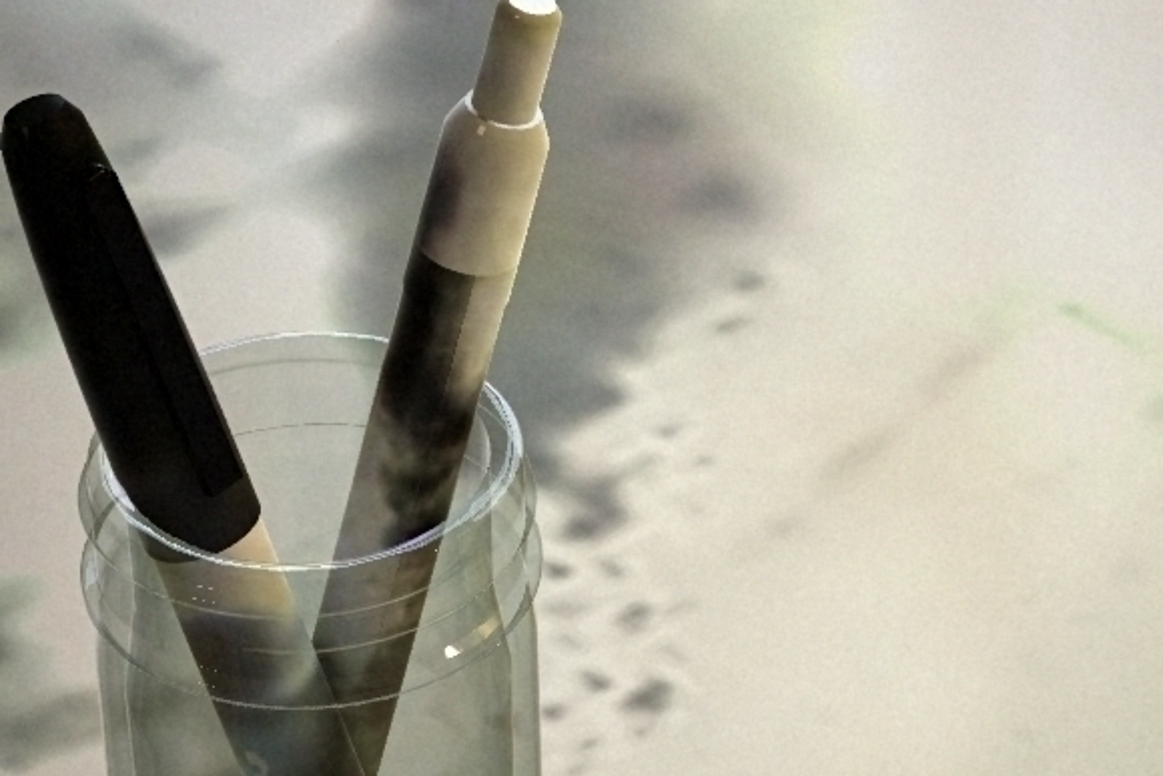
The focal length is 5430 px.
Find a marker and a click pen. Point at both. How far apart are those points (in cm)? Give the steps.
Marker: at (203, 472), depth ≈ 52.4 cm
Click pen: at (454, 247), depth ≈ 52.3 cm
Gap in the image plane ≈ 3.3 cm
Depth gap = 52.4 - 52.3 = 0.1 cm
Total distance = √(gap in the image plane² + depth gap²) = √(3.3² + 0.1²) = 3.3 cm
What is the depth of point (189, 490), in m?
0.527
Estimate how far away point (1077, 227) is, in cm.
74.2
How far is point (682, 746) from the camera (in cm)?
65.6
